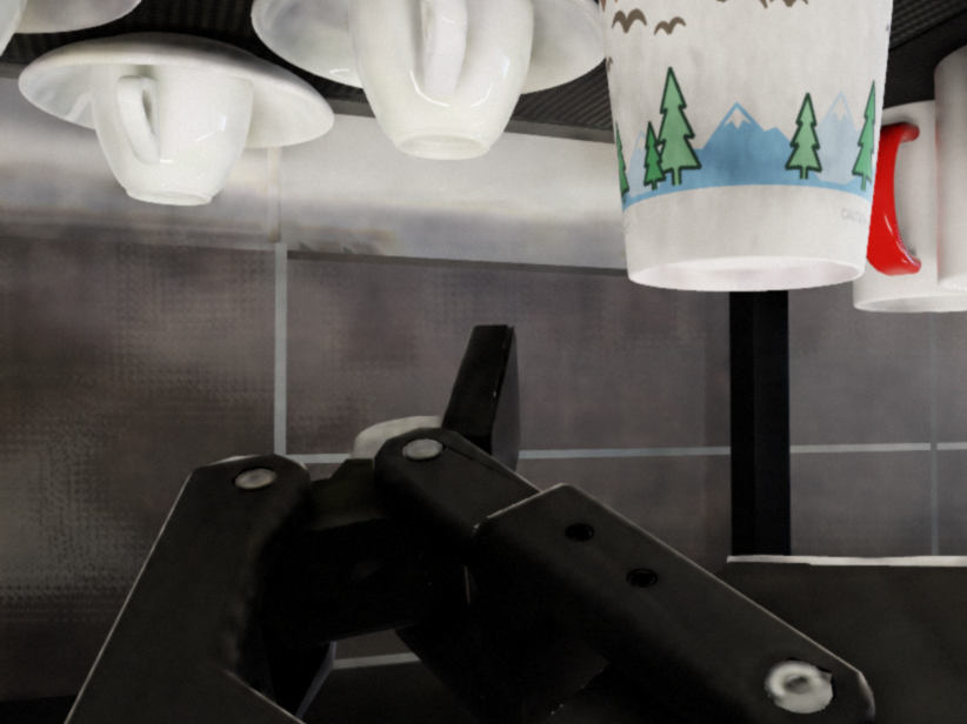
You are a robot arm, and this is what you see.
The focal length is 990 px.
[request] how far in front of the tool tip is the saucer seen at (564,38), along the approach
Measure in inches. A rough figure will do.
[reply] 9 in
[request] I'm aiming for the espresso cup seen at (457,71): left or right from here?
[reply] left
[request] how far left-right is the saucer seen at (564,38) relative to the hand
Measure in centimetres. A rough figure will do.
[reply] 4 cm left
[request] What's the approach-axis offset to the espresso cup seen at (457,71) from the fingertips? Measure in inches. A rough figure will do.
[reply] 6 in
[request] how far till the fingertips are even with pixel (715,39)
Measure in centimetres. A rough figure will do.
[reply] 7 cm
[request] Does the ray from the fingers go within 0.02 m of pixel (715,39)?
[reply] no
